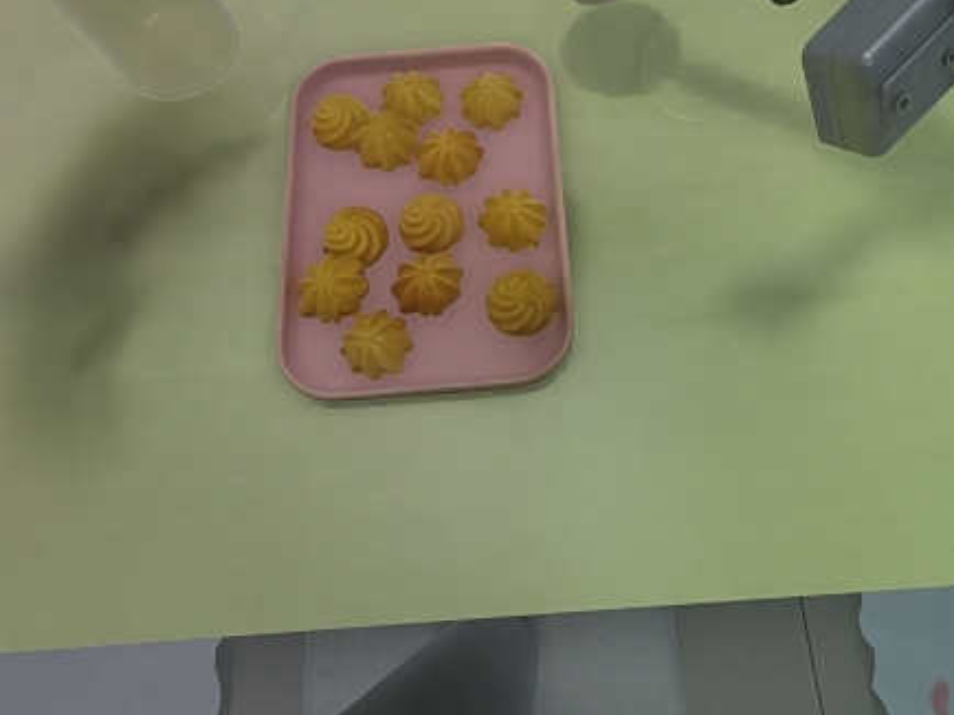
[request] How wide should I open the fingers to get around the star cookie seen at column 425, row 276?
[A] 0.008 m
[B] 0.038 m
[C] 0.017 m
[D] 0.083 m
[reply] [B] 0.038 m
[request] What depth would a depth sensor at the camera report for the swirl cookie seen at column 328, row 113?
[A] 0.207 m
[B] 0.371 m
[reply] [B] 0.371 m
